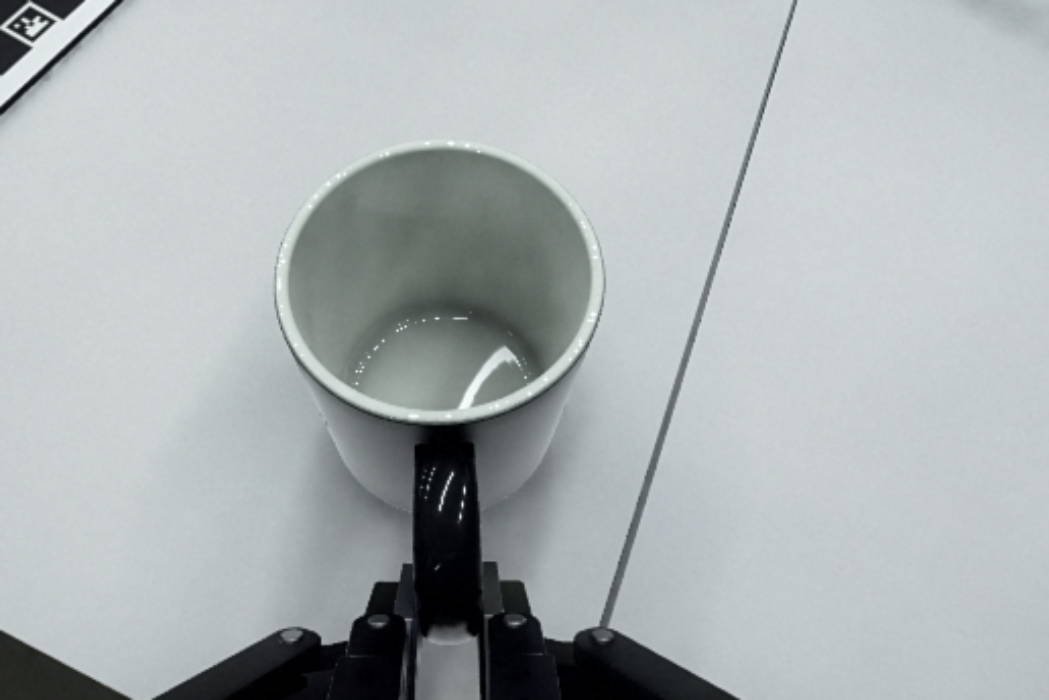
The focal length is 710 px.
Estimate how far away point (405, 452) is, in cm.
17.7
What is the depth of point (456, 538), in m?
0.156
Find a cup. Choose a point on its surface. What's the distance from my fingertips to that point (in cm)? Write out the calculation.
Where the fingertips would meet: pixel (450, 597), depth ≈ 19.9 cm
Cup: pixel (395, 263), depth ≈ 23.8 cm
Forward = object depth - fingertip depth = 23.8 - 19.9 = 3.9 cm
Right of the fingertips ≈ -1.9 cm
Down from the fingertips ≈ -9.6 cm
Straight-line distance = √(forward² + right² + down²) = √(3.9² + (-1.9)² + (-9.6)²) = 10.5 cm
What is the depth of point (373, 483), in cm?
22.4
